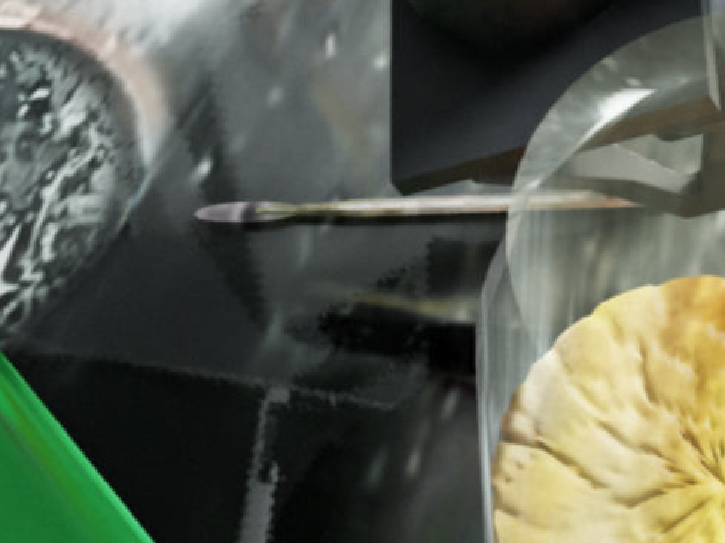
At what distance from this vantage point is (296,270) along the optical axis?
0.485 meters

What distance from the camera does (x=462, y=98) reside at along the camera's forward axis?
377 millimetres

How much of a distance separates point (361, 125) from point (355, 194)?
2.1 cm

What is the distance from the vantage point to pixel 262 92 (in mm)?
512

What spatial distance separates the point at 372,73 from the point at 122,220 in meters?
0.078

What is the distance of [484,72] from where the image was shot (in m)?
0.378

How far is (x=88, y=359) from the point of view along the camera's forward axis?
1.565 feet

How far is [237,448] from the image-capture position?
1.517 ft

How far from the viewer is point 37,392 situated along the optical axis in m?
0.473

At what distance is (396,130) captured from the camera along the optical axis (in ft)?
1.253

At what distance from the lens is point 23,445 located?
42.6 cm

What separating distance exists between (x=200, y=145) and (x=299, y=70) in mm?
34

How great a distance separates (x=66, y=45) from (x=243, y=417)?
0.409ft

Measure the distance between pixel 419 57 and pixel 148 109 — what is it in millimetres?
142

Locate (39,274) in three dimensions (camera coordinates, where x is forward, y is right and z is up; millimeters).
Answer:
(490, -83, -1)

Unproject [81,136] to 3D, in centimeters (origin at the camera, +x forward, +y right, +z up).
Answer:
(51.0, -7.5, 3.6)

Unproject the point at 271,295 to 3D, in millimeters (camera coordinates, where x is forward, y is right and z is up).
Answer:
(482, -23, -6)
